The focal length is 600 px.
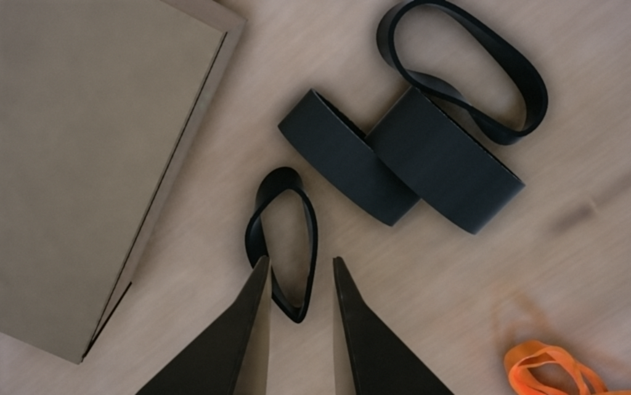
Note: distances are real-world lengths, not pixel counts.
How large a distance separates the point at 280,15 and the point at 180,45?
5.1cm

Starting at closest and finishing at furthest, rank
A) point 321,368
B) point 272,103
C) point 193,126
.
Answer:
point 193,126, point 272,103, point 321,368

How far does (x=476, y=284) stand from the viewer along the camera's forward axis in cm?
21.5

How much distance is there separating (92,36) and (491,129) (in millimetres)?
118

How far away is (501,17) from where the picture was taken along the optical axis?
7.22 inches

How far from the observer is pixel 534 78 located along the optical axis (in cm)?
17.7

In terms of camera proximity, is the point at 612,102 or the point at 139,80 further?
the point at 612,102

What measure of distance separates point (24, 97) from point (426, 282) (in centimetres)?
14.2

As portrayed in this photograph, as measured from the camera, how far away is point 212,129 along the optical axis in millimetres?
197

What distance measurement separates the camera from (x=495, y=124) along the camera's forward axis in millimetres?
181

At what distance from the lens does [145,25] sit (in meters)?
0.141

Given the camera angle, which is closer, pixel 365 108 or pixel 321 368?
pixel 365 108

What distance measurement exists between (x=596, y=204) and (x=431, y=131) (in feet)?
0.241

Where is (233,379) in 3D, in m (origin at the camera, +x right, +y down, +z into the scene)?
(-0.017, 0.037, 0.123)

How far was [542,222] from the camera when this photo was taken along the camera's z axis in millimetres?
207

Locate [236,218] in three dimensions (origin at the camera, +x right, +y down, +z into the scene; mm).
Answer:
(-27, 7, 208)

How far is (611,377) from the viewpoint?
0.749ft
